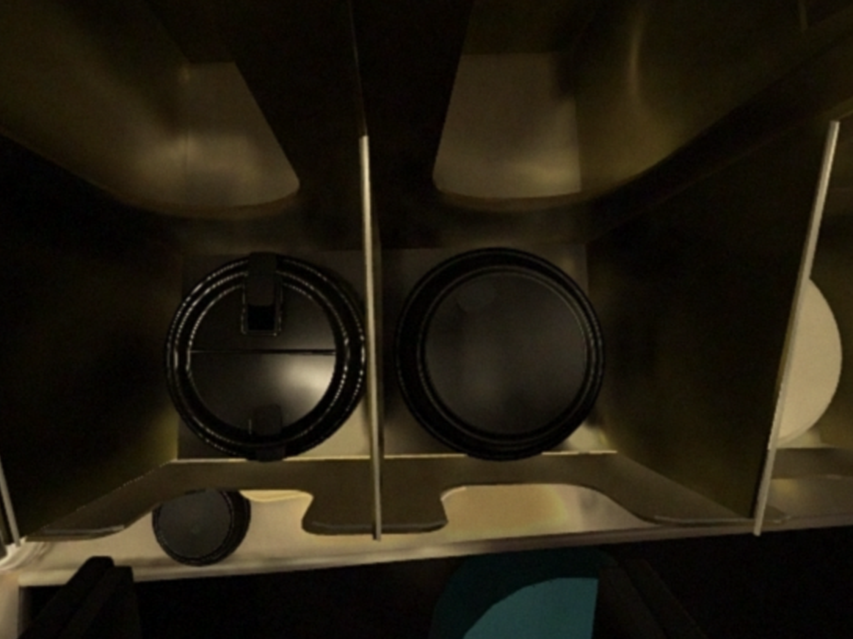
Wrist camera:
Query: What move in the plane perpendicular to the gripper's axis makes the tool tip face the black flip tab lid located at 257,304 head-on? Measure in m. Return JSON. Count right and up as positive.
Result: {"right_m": -0.050, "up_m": 0.020}
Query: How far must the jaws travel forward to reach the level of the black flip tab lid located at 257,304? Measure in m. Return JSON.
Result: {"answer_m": 0.128}
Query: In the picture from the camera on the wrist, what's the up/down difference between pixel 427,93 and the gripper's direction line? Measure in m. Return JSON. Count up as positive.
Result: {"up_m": 0.086}
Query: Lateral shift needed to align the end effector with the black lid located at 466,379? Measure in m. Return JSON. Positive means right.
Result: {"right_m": 0.036}
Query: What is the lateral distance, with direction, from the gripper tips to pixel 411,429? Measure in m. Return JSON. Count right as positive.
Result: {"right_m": 0.016}
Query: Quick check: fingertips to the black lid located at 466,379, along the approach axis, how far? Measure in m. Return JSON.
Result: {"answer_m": 0.111}
